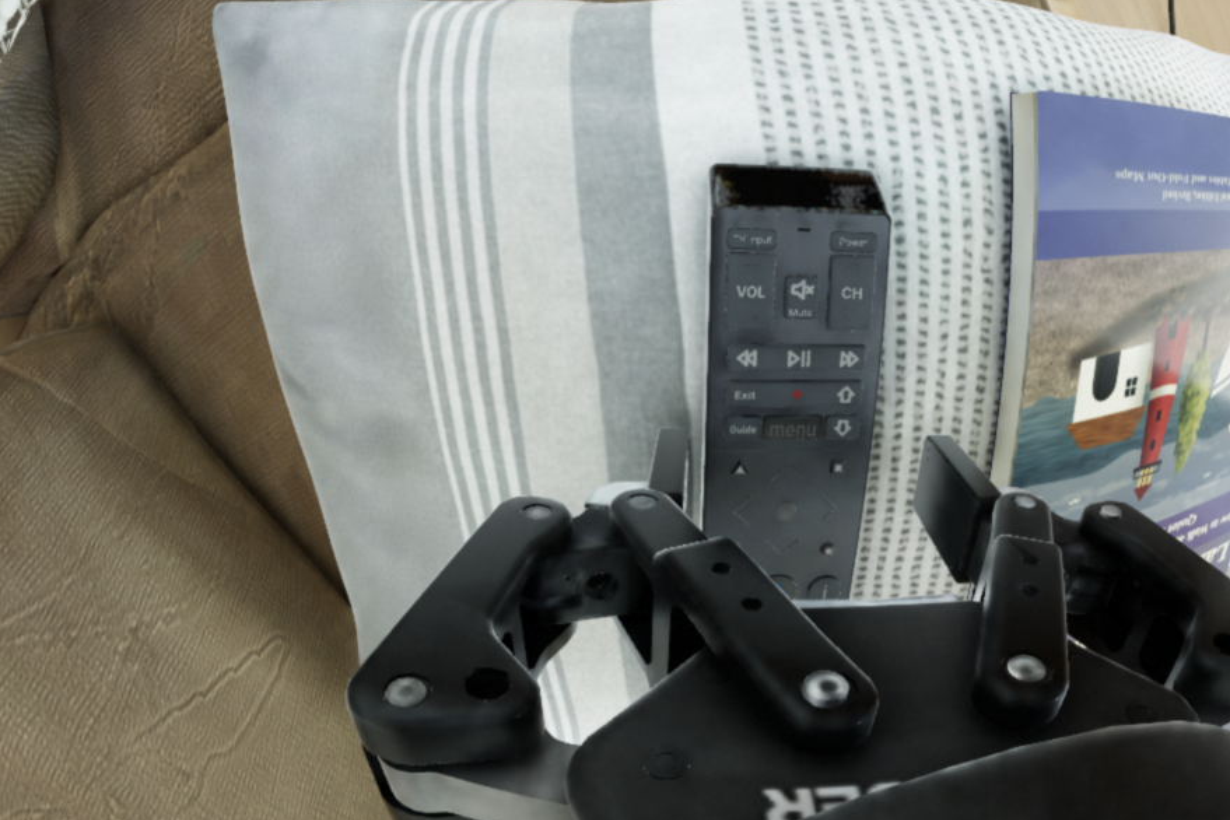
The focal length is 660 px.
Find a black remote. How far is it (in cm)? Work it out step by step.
Pixel: (775, 433)
Opposite edges: (704, 380), (878, 384)
Apparent size = sqrt((878 - 704)^2 + (384 - 380)^2) = 174 px
True size: about 4.4 cm
Depth = focal length * true size / apparent size = 660 * 4.4 / 174 = 16.7 cm
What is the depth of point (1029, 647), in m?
0.068
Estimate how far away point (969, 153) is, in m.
0.166
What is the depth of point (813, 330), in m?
0.157
